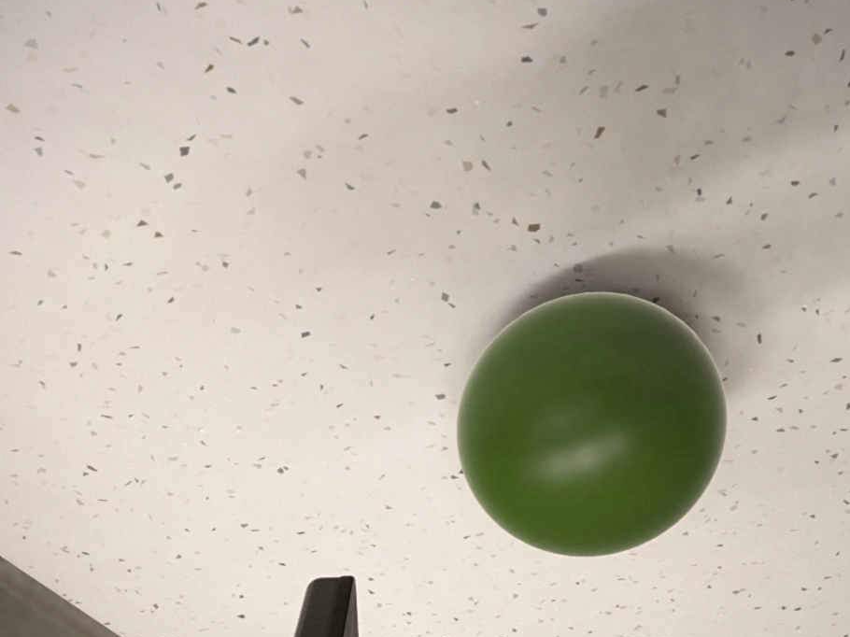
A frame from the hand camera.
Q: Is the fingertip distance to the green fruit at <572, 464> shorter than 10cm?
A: Yep.
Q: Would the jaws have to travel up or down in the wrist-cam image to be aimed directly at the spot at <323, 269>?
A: Up.
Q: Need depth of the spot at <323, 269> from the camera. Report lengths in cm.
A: 26.1cm.
